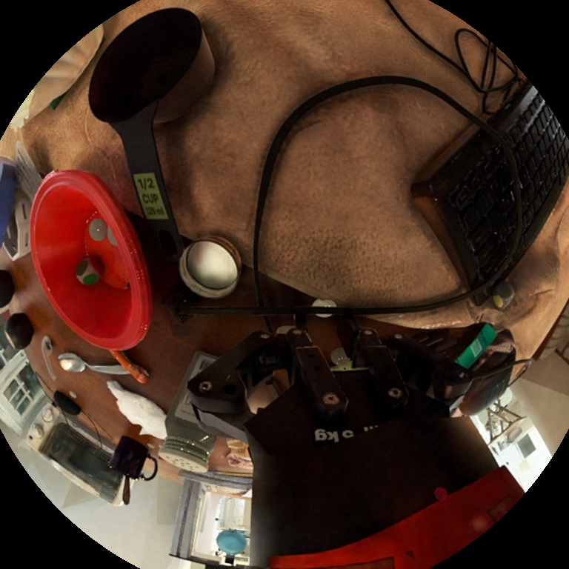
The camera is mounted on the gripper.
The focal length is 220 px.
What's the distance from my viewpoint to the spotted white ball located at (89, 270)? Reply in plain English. The distance from the camera to the spotted white ball located at (89, 270) is 13.5 centimetres.
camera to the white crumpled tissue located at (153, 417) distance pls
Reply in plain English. In this image, the depth of the white crumpled tissue located at (153, 417) is roughly 23.7 centimetres.
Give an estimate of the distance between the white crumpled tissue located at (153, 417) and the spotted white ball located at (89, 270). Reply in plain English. A string stretched from the white crumpled tissue located at (153, 417) to the spotted white ball located at (89, 270) would measure 22.9 centimetres.
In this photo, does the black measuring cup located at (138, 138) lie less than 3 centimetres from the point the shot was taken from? Nope.
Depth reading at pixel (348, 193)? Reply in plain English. Pixel (348, 193) appears at a camera distance of 12.5 centimetres.
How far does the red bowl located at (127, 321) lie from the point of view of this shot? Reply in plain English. From the viewpoint of this photo, the red bowl located at (127, 321) is 13.1 centimetres away.
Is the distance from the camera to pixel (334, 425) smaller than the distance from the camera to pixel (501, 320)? Yep.
